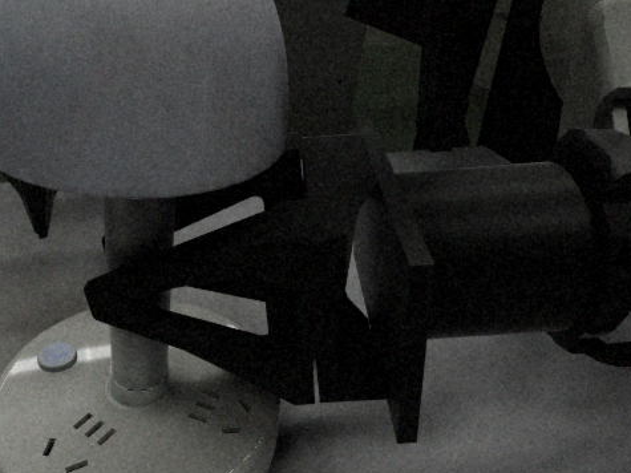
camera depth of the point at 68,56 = 110 millimetres
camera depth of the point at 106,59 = 111 millimetres
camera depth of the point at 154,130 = 118 millimetres
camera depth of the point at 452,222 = 165 millimetres
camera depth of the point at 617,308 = 169 millimetres
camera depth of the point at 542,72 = 1487 millimetres
